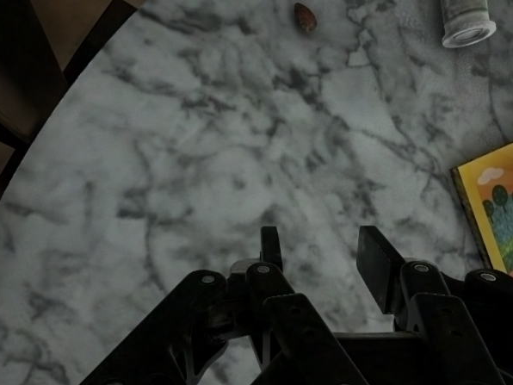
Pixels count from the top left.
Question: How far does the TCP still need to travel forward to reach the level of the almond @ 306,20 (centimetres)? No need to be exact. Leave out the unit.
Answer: 13

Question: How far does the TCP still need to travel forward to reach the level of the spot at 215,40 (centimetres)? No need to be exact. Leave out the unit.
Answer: 12

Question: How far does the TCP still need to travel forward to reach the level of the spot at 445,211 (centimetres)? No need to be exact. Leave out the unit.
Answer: 12

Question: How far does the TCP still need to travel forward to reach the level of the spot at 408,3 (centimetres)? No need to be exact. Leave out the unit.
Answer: 17

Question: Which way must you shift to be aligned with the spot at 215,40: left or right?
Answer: left

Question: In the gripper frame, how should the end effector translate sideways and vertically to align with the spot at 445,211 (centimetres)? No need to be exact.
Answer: right: 12, down: 3

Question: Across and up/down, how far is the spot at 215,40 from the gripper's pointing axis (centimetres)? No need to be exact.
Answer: left: 5, up: 9

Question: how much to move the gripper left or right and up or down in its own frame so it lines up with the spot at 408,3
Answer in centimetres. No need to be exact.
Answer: right: 9, up: 12

